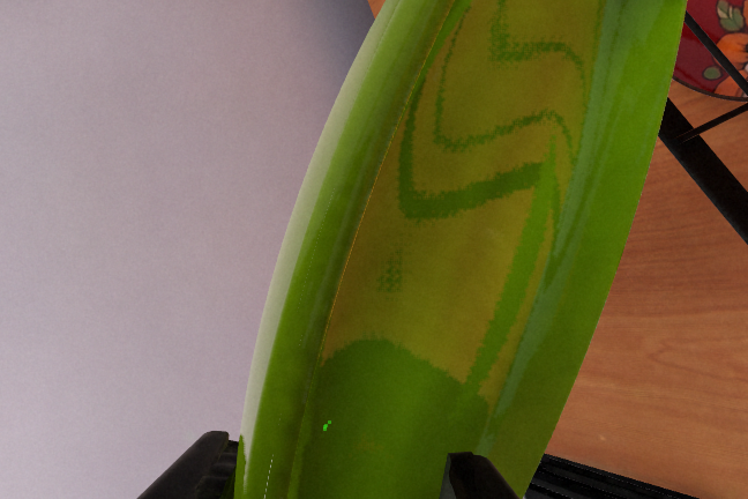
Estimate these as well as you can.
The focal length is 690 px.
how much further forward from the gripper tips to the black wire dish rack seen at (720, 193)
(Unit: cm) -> 16.6 centimeters
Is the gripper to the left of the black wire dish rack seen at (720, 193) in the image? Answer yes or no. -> Yes
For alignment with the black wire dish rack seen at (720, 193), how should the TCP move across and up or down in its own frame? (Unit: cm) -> Right by 12.6 centimeters and down by 2.0 centimeters
